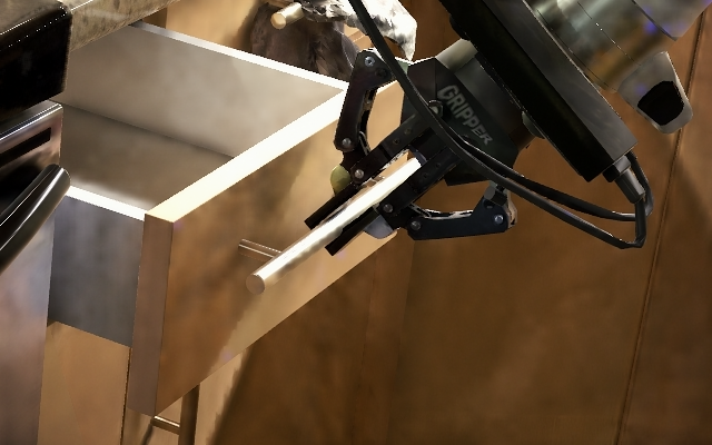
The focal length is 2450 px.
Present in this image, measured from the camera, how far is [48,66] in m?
1.227

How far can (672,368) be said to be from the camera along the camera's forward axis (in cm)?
208.7

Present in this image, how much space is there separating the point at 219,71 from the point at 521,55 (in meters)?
0.336

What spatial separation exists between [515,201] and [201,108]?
1.919ft

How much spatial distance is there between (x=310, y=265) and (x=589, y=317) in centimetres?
69.0

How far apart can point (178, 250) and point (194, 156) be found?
0.925 feet

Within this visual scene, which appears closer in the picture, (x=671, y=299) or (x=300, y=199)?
(x=300, y=199)

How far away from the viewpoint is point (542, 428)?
216.7 cm

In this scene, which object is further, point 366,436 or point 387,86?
point 366,436

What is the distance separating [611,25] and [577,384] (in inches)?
33.87

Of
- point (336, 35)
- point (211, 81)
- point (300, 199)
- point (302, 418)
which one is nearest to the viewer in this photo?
point (300, 199)

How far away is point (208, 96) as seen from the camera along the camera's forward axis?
1566 millimetres

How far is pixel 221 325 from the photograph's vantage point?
4.487ft

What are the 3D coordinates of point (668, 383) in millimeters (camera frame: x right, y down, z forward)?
(267, 137, 2094)

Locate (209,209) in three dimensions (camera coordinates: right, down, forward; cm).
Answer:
(-7.8, -0.7, 131.0)

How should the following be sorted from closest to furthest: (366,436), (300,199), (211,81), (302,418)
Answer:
(300,199)
(211,81)
(302,418)
(366,436)

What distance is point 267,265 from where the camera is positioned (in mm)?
1329

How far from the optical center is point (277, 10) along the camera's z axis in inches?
68.43

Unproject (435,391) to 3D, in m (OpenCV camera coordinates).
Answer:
(0.072, 0.152, 2.205)

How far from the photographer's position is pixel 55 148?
49.87 inches

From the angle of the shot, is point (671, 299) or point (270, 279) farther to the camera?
point (671, 299)

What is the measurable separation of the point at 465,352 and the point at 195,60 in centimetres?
68.3

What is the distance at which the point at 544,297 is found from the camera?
212.2cm
